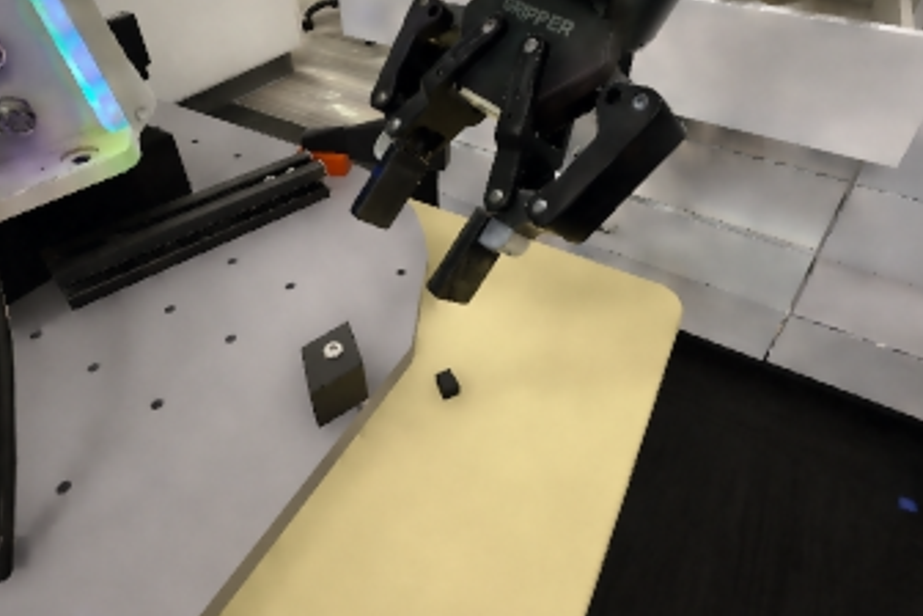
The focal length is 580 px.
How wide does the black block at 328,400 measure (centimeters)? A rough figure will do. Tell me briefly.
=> Somewhere near 2 cm.
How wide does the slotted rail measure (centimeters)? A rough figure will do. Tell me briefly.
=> Somewhere near 3 cm.
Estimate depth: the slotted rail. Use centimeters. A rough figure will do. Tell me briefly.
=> 36 cm or so.
